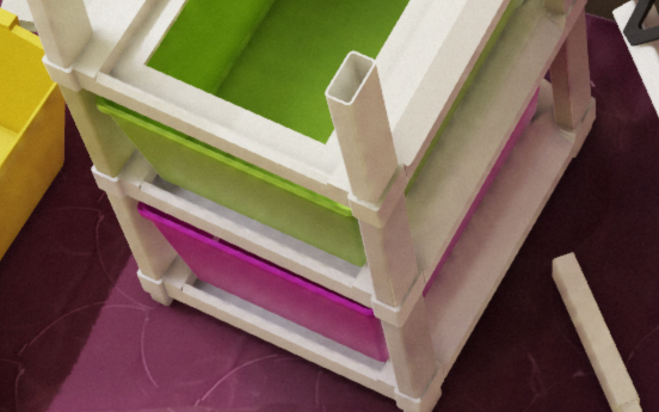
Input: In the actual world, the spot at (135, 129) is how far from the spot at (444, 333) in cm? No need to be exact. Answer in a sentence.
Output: I'd say 36 cm.
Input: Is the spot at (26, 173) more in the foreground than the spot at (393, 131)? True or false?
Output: false
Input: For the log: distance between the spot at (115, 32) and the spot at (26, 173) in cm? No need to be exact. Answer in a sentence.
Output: It comes to 37 cm.
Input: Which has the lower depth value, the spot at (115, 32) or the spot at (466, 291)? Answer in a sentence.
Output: The closer one is the spot at (115, 32).
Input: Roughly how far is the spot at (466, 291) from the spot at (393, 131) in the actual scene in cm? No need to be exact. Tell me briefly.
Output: Estimated: 35 cm.
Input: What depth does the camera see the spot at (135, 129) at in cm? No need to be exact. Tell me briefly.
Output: Around 172 cm.
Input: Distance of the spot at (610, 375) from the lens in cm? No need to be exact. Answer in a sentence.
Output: The camera is 190 cm from the spot at (610, 375).
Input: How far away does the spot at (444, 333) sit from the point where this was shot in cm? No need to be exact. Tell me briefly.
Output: Somewhere near 191 cm.
